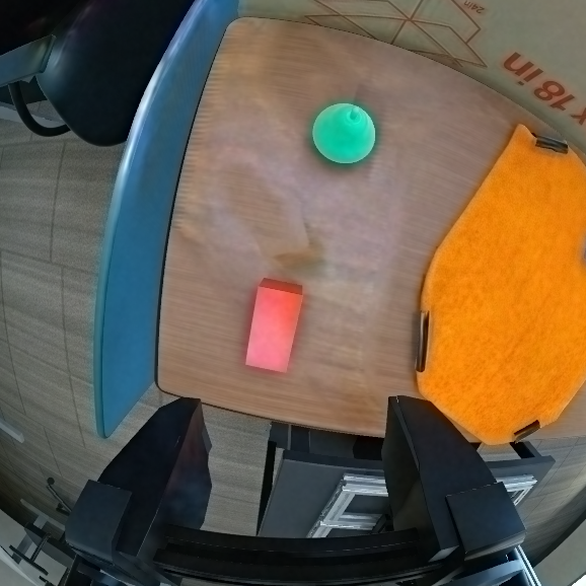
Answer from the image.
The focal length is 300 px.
Which is at a greater distance from the camera, the point at (362, 39) or the green pear near (347, 123)?
Probably the point at (362, 39).

I need to know: is the orange cloth near (556, 324) over 0.5 m from the camera?
No

Which object has the greater depth, the point at (211, 125) or the point at (231, 482)?
The point at (231, 482) is more distant.

The red arch block near (278, 314) — depth?
About 0.192 m from the camera.

Give the depth of the point at (217, 232) relative to the camera.
The camera is 0.208 m from the point at (217, 232).

what depth is the point at (526, 261) at
It's about 0.202 m away.

Estimate depth: the point at (61, 445).
1.191 m from the camera.

From the camera, how far is the point at (239, 506)?
That's 1.213 m.

